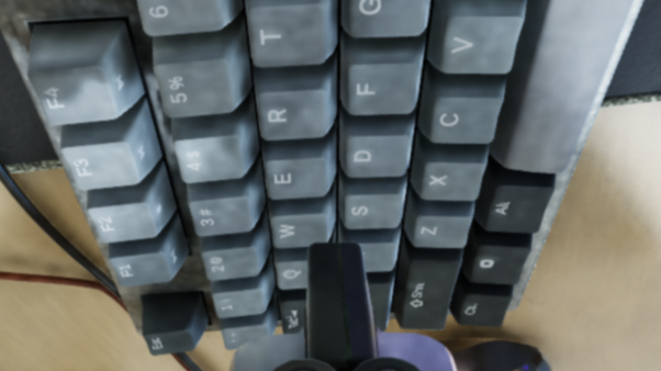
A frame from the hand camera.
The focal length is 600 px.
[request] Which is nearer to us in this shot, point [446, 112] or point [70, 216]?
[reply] Closer: point [446, 112]
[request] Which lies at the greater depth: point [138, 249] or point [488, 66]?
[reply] Probably point [138, 249].
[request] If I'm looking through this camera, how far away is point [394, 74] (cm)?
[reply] About 12.4 centimetres from the camera.
